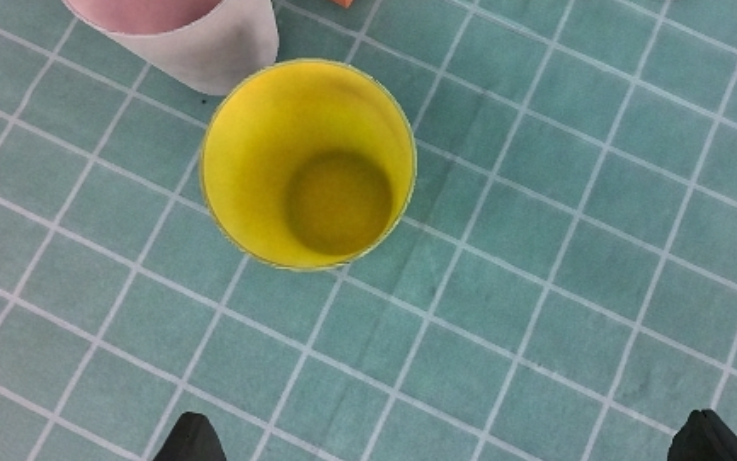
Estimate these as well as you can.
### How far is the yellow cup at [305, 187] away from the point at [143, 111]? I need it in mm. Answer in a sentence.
The point at [143, 111] lies at a distance from the yellow cup at [305, 187] of about 95 mm.

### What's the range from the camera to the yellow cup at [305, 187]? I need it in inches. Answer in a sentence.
The yellow cup at [305, 187] has a depth from the camera of 10.5 in.

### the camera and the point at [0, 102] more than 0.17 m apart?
Yes.

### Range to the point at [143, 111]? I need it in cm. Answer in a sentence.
The point at [143, 111] sits 28.1 cm from the camera.

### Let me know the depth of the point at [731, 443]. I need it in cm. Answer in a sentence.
The z-distance from the camera to the point at [731, 443] is 9.9 cm.

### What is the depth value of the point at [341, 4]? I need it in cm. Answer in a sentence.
The point at [341, 4] lies at roughly 27.9 cm from the camera.

